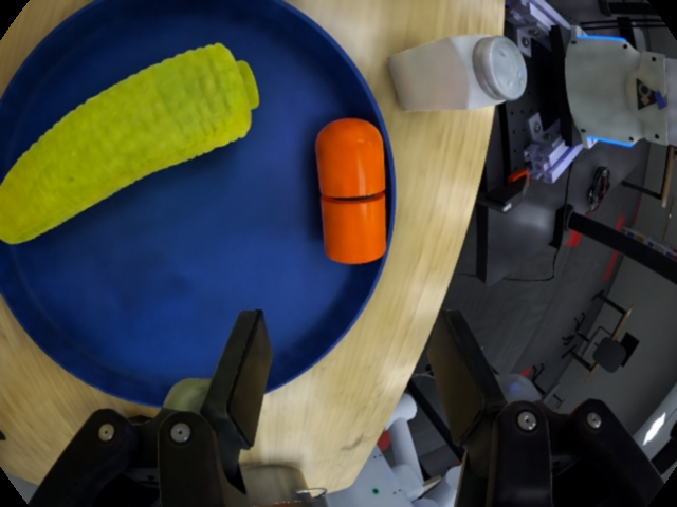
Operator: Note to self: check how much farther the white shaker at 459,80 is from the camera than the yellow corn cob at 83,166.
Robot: ~0.031 m.
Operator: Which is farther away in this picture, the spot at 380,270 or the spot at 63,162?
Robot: The spot at 380,270.
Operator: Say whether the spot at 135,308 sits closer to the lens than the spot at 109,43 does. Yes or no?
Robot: No.
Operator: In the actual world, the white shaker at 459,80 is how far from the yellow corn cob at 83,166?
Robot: ~0.152 m.
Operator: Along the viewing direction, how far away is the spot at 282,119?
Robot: ~0.122 m.
